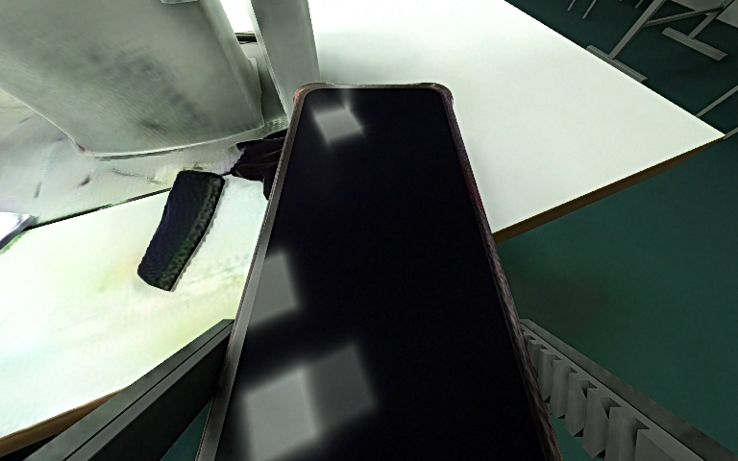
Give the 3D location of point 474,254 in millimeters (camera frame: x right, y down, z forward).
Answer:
(33, 8, 72)

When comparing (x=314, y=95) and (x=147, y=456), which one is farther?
(x=314, y=95)

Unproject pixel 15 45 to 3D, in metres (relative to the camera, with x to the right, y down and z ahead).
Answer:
(-0.165, -0.086, 0.107)

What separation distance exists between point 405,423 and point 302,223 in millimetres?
61

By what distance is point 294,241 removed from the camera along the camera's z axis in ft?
0.245

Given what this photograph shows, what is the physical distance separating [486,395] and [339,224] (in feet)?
0.198

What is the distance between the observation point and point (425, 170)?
3.56 inches

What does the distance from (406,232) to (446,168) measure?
35 mm

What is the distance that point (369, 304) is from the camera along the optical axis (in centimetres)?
6.4

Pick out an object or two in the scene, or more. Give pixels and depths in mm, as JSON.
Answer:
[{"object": "black cloth strip", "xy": [201, 201], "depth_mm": 143}]

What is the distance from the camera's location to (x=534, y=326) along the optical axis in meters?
0.065

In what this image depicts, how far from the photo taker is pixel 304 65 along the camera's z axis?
0.486ft

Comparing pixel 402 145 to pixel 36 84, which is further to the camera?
pixel 36 84

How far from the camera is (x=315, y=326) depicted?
6.2cm

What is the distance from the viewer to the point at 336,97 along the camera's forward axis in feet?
0.382

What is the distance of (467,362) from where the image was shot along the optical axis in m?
0.057

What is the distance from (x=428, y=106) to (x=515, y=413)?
0.390 ft

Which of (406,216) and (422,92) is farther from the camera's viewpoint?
(422,92)
